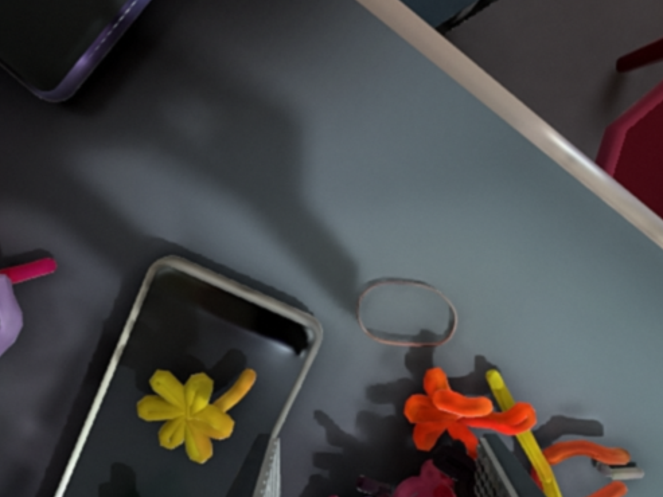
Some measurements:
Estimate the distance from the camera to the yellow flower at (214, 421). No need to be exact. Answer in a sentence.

The depth of the yellow flower at (214, 421) is 18 centimetres.

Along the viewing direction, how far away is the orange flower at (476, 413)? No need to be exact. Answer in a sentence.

The distance from the camera to the orange flower at (476, 413) comes out to 19 centimetres.

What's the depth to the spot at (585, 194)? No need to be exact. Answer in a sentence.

From the look of it, the spot at (585, 194) is 20 centimetres from the camera.

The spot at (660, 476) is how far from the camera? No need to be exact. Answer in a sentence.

The camera sees the spot at (660, 476) at a depth of 22 centimetres.

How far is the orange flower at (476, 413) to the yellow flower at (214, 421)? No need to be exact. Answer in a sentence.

The segment joining the orange flower at (476, 413) and the yellow flower at (214, 421) has a length of 11 centimetres.

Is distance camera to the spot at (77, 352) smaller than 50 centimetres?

yes

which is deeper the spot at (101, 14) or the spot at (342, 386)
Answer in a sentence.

Between the spot at (101, 14) and the spot at (342, 386), the more distant from the lens is the spot at (342, 386).

